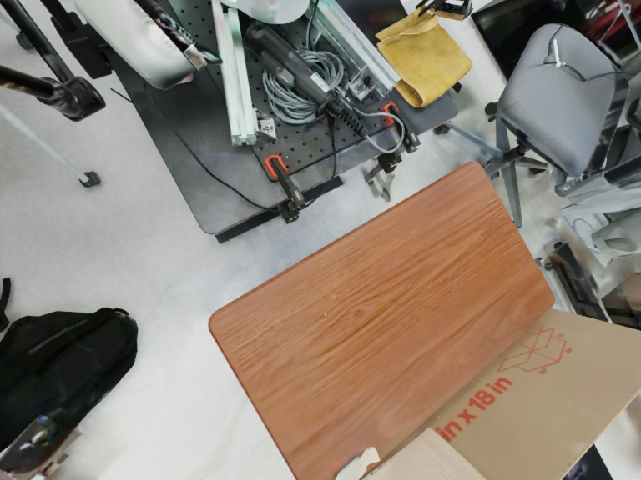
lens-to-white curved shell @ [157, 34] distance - 358 mm.
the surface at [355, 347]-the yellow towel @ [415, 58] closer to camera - The surface at [355, 347].
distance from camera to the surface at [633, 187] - 915 mm.
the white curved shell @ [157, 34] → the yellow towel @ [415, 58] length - 482 mm.
